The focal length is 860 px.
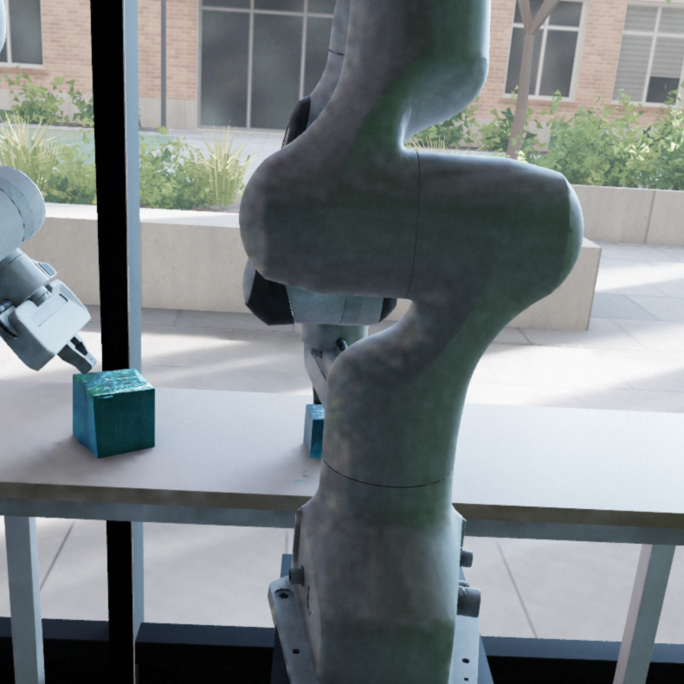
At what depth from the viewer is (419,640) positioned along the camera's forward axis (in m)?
0.63

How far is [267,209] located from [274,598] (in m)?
0.34

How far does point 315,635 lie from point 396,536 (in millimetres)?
99

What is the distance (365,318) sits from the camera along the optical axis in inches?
39.74

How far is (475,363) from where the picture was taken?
0.67 m

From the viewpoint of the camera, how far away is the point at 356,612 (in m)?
0.63

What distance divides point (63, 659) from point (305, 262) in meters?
1.23

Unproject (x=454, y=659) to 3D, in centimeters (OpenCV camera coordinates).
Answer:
(8.8, 25.0, 67.6)

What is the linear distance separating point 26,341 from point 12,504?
219 mm

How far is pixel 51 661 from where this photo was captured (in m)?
1.59

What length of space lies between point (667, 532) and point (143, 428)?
2.322 ft

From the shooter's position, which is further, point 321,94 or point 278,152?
point 321,94

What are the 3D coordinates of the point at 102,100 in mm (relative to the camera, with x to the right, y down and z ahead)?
(-350, -352, 1267)

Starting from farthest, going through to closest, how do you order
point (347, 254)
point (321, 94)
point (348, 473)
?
point (321, 94), point (348, 473), point (347, 254)

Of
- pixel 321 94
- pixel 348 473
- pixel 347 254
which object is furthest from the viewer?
pixel 321 94

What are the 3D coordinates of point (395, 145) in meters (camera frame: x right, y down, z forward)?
(0.038, -0.140, 0.625)

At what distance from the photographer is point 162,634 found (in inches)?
62.23

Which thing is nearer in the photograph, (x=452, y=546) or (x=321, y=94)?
(x=452, y=546)

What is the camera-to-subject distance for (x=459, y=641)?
69.9 centimetres

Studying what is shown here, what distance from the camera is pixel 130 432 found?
3.732 feet

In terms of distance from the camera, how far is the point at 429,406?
65.0cm

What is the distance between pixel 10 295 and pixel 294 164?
1.984 ft

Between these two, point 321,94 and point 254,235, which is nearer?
point 254,235
